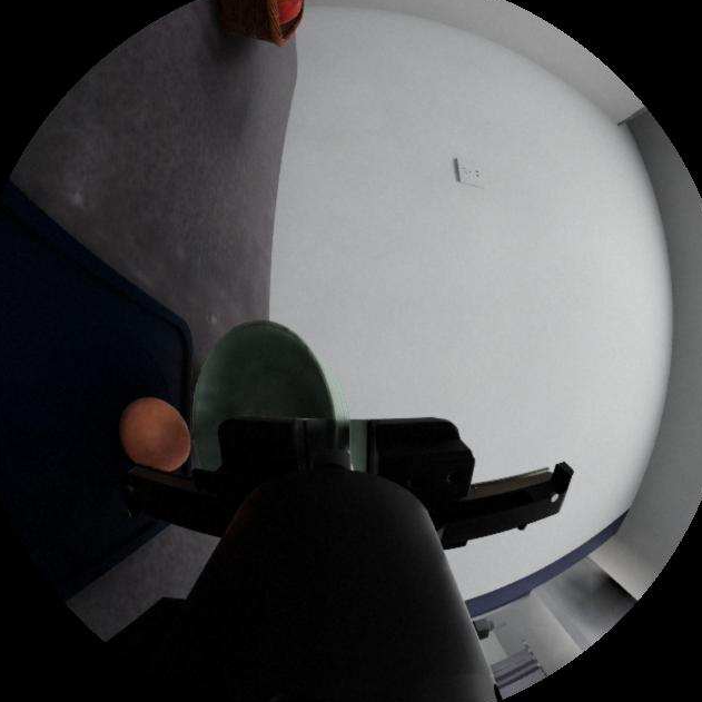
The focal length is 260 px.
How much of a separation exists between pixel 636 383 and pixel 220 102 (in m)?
1.721

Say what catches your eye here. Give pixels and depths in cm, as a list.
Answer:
- brown egg (145, 427): 9.7 cm

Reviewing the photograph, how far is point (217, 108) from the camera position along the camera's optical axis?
0.168m

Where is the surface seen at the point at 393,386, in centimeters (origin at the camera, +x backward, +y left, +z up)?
(-61.1, -10.0, -8.4)

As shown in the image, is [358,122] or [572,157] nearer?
[358,122]

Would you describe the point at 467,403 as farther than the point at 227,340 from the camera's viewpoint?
Yes

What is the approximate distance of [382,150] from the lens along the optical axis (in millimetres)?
550

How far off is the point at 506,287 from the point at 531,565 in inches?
53.46

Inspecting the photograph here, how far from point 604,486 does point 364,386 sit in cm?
146.9

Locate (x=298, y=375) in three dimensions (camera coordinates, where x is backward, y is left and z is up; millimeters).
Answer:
(-195, 39, -18)

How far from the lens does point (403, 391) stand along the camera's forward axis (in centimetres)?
61.5

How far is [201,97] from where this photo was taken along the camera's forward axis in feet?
0.439

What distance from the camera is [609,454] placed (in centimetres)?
76.0

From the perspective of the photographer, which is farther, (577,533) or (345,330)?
(577,533)

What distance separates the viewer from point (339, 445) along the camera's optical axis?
12.3cm

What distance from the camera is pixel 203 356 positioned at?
0.791 feet

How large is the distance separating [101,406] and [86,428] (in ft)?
0.055

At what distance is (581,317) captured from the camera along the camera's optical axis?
2.154ft
